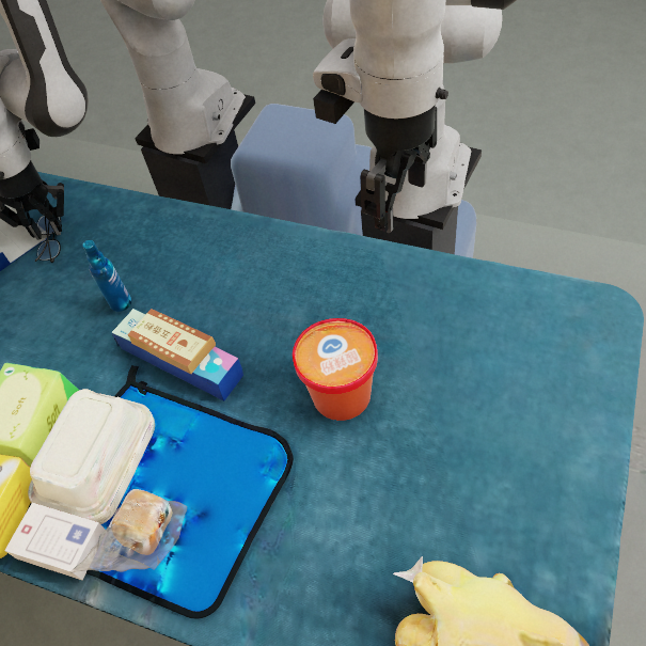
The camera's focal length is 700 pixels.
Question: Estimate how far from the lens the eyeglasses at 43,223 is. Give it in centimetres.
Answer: around 134.6 cm

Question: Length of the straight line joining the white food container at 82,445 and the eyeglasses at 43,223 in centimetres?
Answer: around 55.7 cm

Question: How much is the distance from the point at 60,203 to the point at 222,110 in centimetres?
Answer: around 39.6 cm

